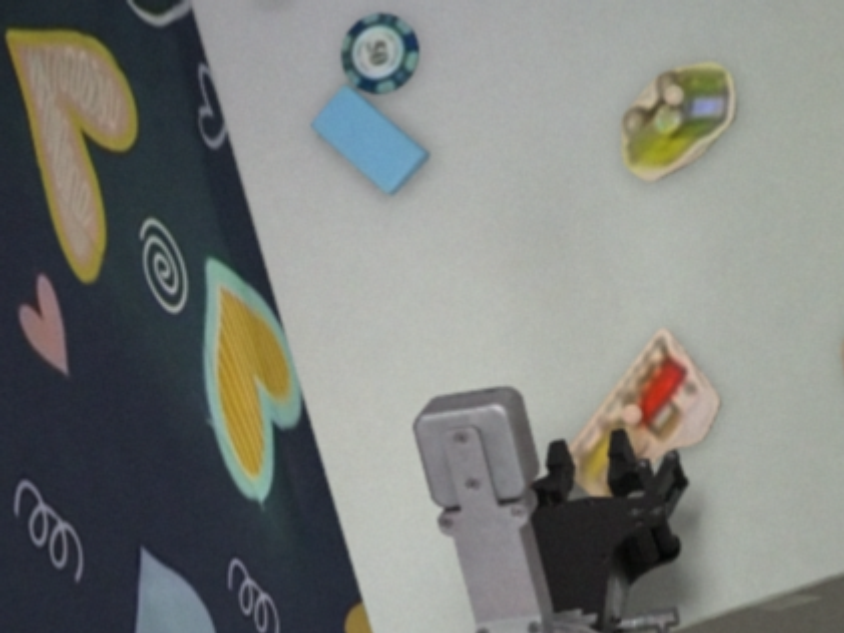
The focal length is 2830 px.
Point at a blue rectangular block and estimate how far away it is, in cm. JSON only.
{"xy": [373, 137], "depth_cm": 141.1}
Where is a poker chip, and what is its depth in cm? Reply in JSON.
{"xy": [371, 63], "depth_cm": 141.9}
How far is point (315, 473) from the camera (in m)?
1.48
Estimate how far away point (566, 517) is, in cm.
128.6
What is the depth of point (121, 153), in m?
1.34
